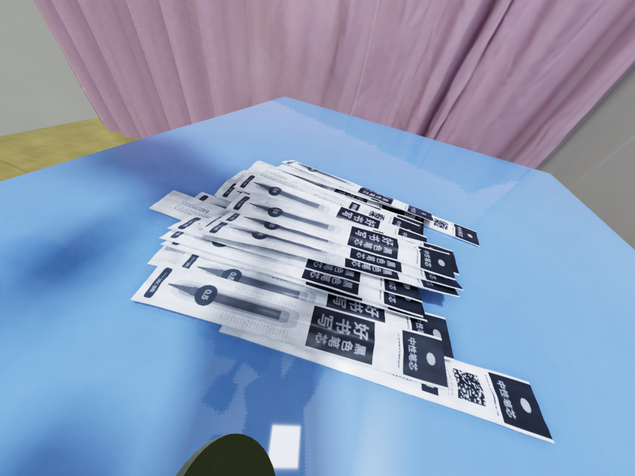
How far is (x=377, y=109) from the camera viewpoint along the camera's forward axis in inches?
38.61

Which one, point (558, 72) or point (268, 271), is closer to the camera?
point (268, 271)

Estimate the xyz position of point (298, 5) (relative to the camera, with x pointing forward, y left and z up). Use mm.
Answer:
(836, 81, 985)

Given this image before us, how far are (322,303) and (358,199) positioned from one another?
0.419 ft

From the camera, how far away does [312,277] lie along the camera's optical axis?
0.418 feet

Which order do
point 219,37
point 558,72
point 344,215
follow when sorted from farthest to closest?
point 219,37, point 558,72, point 344,215

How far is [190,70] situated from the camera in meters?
1.180

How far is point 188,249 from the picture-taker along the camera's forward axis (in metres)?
0.131

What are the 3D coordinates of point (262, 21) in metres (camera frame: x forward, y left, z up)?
(0.906, 0.252, 0.995)

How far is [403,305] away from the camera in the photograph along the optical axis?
12.4 centimetres

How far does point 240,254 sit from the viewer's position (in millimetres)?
133

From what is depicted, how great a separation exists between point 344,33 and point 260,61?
0.448 meters

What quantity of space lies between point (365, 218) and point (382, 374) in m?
0.112

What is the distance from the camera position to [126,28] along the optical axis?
3.853 ft

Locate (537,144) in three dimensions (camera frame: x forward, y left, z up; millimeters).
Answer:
(875, -974, 415)

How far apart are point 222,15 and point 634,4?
1.492 m

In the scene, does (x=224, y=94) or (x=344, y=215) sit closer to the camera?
(x=344, y=215)

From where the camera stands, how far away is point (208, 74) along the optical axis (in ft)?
3.755

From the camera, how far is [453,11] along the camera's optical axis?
707 mm

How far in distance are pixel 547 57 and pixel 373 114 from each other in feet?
2.026

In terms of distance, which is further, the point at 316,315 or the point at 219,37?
the point at 219,37

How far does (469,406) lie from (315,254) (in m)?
0.114

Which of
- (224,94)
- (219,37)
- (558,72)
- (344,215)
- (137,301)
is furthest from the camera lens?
(224,94)
